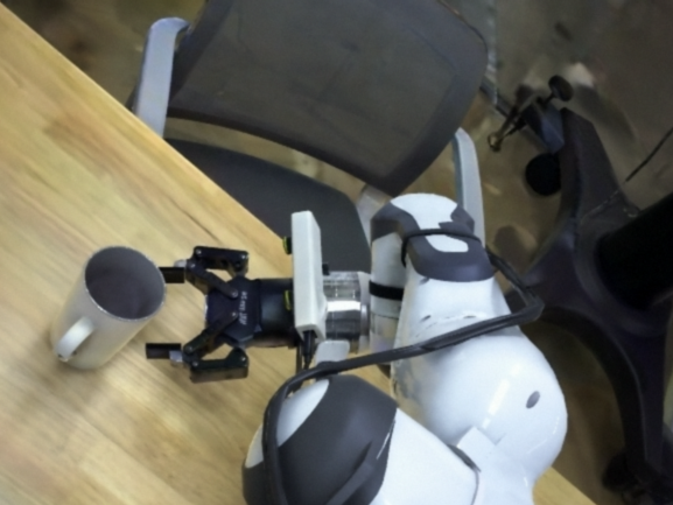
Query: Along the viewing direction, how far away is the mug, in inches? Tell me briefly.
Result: About 35.9in from the camera.
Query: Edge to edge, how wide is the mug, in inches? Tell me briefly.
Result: I'd put it at 3.1in.
